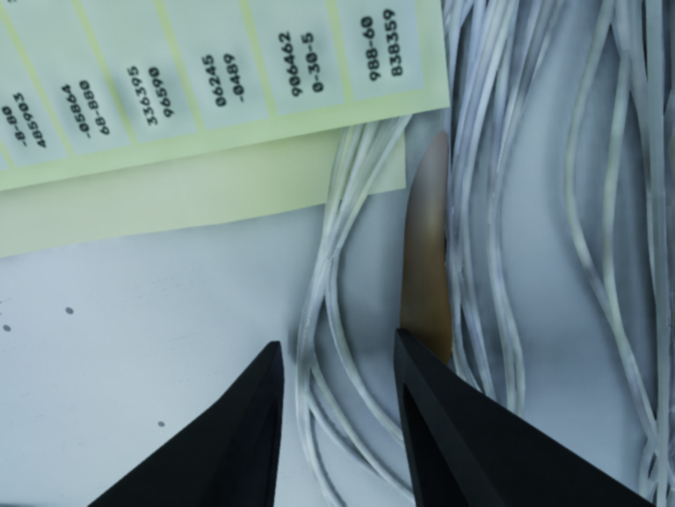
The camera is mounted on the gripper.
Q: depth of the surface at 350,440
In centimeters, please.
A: 13.5
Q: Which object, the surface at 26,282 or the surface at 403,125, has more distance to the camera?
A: surface at 26,282
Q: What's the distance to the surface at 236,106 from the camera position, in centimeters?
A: 8.4
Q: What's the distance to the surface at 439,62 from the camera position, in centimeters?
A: 7.8
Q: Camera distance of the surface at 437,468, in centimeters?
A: 8.8
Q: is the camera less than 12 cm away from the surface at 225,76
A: yes
